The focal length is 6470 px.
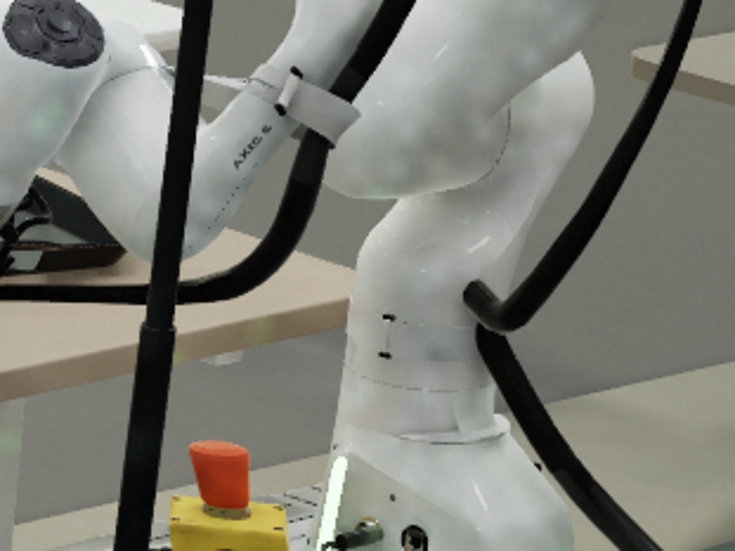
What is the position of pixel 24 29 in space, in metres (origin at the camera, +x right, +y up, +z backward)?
(-0.226, 0.162, -4.269)

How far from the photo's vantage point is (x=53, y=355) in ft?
15.294

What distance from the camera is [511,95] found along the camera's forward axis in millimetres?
4524

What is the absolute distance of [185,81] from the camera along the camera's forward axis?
420.3cm

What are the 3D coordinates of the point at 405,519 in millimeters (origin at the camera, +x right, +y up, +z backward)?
(27, -173, -4609)

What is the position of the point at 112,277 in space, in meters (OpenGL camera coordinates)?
(-0.192, -0.002, -4.876)

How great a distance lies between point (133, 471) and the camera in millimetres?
4273

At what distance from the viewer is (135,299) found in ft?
14.524

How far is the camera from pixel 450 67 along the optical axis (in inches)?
177.21

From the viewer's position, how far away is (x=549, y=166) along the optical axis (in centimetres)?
463.0

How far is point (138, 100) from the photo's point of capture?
4330mm

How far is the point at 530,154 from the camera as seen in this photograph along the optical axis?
4.611m
